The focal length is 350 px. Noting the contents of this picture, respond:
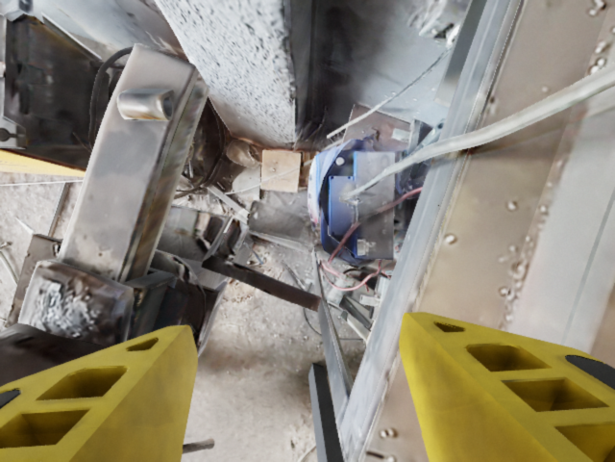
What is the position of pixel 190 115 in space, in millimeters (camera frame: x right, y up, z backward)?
(-102, 101, -301)

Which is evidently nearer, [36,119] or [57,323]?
[57,323]

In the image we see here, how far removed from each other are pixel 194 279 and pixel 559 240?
0.30 meters

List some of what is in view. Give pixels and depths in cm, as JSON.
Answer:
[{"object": "light tan block", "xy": [276, 174], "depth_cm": 104.8}, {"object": "short metal tube", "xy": [144, 109], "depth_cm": 25.1}, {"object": "grey cable", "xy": [567, 97], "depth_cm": 10.9}]

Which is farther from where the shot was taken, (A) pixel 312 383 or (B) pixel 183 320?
(A) pixel 312 383

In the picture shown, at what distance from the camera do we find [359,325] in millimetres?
934

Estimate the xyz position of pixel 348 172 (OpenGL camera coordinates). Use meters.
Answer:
(0.082, 0.117, -0.695)

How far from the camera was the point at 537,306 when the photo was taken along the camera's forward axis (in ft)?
0.50

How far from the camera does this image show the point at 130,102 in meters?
0.25

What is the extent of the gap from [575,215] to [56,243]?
417 mm

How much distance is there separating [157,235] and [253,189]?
0.80 metres

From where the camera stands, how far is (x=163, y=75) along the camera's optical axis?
0.894ft

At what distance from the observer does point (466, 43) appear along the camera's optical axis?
0.673ft

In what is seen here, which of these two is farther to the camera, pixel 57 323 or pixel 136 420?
pixel 57 323

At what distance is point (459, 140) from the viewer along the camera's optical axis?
150 mm

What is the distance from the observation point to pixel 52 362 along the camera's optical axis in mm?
232

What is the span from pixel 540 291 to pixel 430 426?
10.6 cm

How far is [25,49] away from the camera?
0.67 metres
